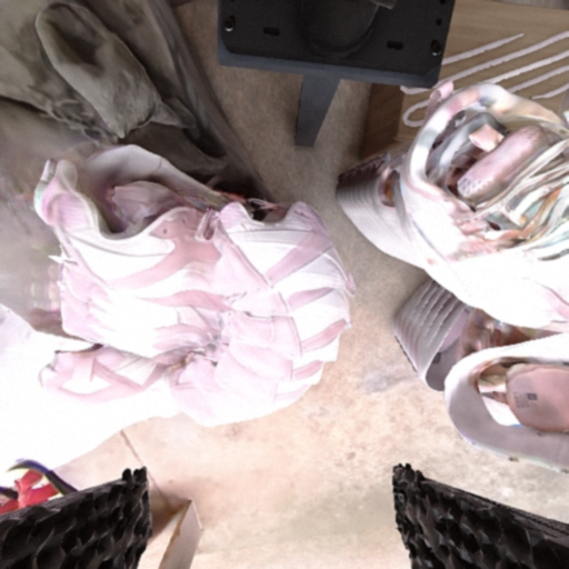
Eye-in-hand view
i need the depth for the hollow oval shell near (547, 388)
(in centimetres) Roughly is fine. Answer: 33 centimetres
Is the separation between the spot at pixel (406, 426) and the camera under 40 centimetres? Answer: no
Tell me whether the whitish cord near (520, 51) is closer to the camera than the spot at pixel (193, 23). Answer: yes
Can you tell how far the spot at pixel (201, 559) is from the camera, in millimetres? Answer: 1005 millimetres
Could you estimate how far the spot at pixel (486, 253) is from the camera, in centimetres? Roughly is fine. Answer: 22 centimetres
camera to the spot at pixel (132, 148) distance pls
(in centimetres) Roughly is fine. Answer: 22 centimetres
